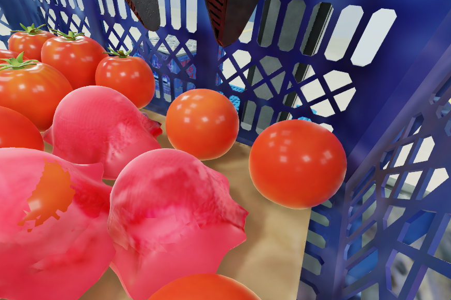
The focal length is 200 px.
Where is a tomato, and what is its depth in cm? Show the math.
Location: (216, 128)
Opposite edges: (169, 107), (236, 138)
Span in the image = √((236 − 169)² + (138 − 107)²) = 74 px
Physical span ≈ 6.0 cm
Distance = focal length × physical span ÷ span in the image = 200 × 6.0 ÷ 74 = 16.2 cm
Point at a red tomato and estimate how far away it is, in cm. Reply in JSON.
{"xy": [141, 93], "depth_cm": 21.1}
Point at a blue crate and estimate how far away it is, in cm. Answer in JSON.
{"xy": [431, 72], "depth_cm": 11.6}
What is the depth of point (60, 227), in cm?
9.2
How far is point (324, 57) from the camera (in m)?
0.147
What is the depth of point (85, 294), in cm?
10.5
